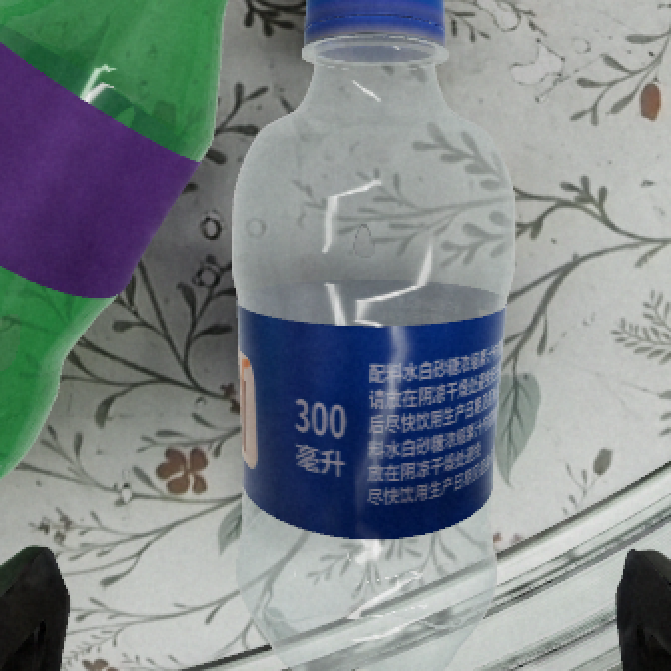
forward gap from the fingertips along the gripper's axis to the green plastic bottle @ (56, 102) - 0.04 m
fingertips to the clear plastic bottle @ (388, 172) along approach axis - 0.04 m
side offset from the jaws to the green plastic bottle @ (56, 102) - Left: 0.05 m
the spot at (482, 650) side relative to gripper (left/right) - Right
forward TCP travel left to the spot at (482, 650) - 0.05 m
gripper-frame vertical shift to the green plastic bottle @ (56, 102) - Up: 0.07 m
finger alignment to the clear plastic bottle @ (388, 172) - Right: 0.01 m / up: 0.06 m
